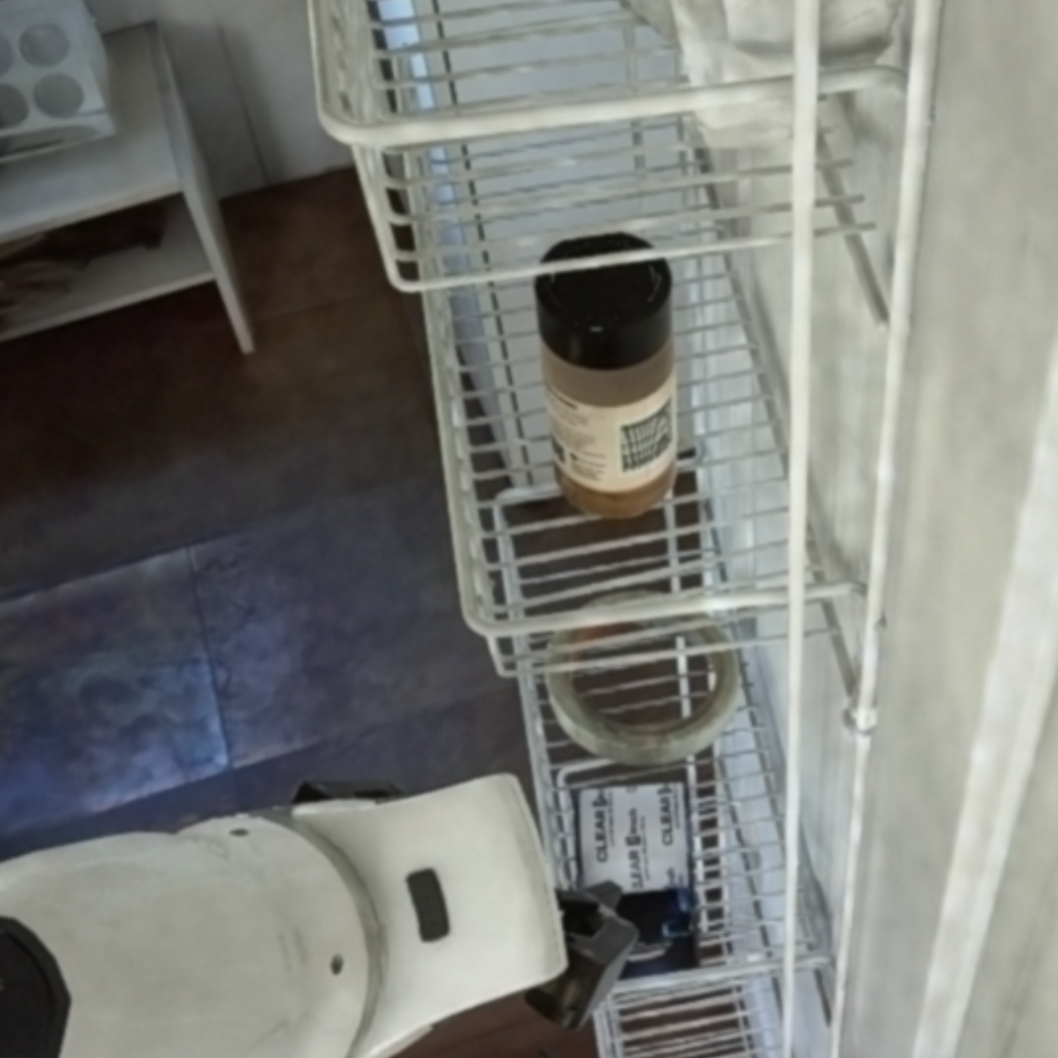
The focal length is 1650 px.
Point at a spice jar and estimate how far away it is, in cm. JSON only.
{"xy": [598, 424], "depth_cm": 54.1}
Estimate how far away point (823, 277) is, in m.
0.51
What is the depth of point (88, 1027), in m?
0.37
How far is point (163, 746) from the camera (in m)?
1.72
